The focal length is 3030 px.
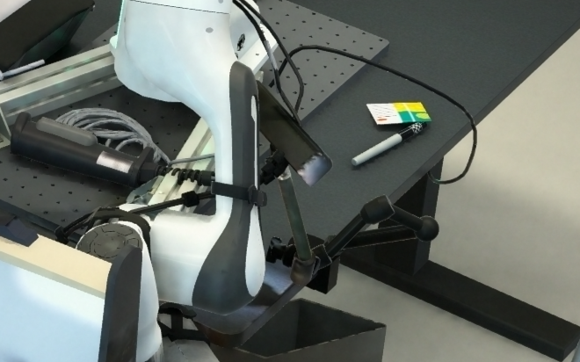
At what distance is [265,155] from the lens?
372.7cm

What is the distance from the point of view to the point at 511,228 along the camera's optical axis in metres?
4.92

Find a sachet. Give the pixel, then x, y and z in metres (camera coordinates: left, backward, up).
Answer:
(380, 113), at (-0.114, -3.824, 0.085)

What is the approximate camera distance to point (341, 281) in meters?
4.76

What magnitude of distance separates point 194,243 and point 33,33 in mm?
709

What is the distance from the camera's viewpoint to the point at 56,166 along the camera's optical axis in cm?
363.5

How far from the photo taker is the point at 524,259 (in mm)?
4851

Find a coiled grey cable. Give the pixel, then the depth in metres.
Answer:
(67, 118), 3.696 metres

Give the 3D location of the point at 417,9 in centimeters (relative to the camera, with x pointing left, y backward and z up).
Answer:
(-17.1, -405.3, 22.9)

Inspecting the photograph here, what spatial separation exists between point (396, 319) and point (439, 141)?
929 mm

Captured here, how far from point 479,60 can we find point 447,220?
98.0 centimetres

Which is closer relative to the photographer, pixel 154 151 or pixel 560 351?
pixel 154 151

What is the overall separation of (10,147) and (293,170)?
0.35 meters

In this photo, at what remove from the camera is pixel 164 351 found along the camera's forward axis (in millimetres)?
3218

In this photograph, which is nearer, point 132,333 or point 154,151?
point 132,333

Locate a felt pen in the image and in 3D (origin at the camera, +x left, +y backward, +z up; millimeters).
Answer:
(399,137), at (-136, -3777, 54)

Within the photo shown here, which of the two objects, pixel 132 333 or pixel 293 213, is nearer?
pixel 132 333

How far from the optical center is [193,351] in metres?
3.21

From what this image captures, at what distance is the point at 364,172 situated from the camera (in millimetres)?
3728

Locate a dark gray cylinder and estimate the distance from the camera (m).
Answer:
[126,171], 3.603 m

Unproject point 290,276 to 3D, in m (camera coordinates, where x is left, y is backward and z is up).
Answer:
(0.000, -3.443, -0.108)
